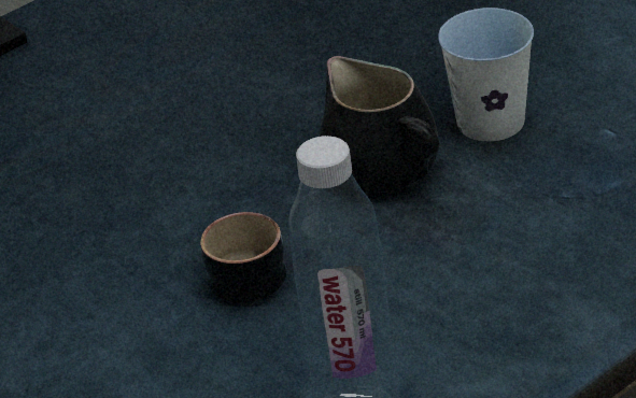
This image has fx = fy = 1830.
1. Find how much deeper the small black cup at pixel (x=238, y=252) is than the clear plastic water bottle at pixel (x=333, y=313) in this image. I need it in meters. Tell me briefly.
Close to 0.23 m.
2. How far is the black pitcher at pixel (x=393, y=117) from me, looking through this camera? I need it in meters. Tell me briefly.
Its depth is about 1.33 m.
3. Estimate the distance that separates pixel (x=432, y=379) and the small black cup at pixel (x=238, y=252). I need it in meters. Tell me briefly.
Straight line: 0.19 m.
